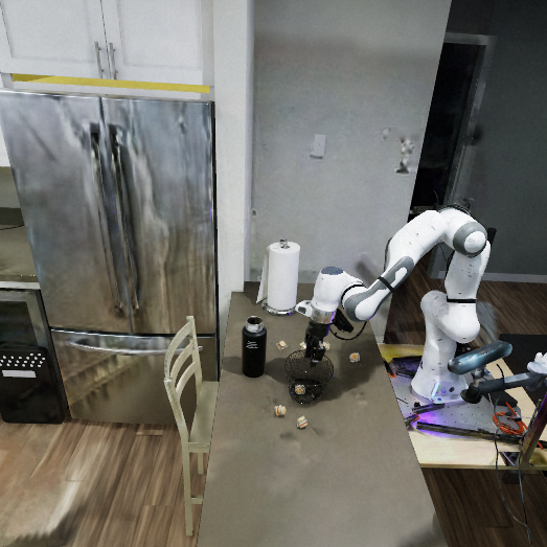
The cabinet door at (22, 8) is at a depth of 1.84m.
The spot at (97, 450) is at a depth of 2.49m.
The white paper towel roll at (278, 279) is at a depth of 2.02m.
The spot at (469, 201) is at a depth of 1.98m.
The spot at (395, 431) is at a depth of 1.47m.
